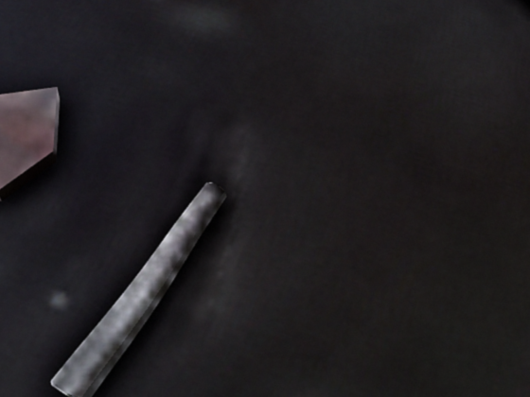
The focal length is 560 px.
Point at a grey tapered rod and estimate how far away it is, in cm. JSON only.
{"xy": [112, 331], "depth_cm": 15.3}
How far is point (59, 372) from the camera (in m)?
0.147
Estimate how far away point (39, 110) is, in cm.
19.3
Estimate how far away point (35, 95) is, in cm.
19.6
